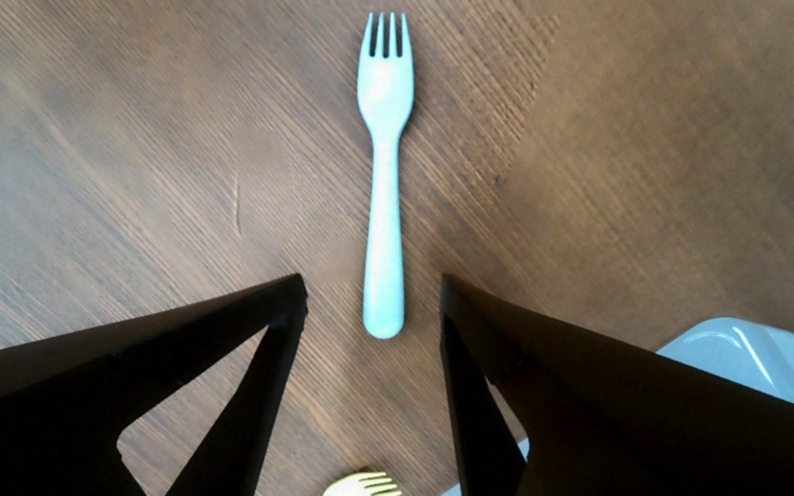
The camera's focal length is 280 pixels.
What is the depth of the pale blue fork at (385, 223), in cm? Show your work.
Physical size ≈ 13.2 cm
Opposite edges: (385, 59), (385, 337)
Apparent size = 337 − 59 = 278 px
Distance from the camera = focal length × physical size / apparent size = 280 × 13.2 / 278 = 13.3 cm
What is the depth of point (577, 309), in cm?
15.3
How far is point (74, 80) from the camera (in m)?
0.135
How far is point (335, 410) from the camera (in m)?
0.165
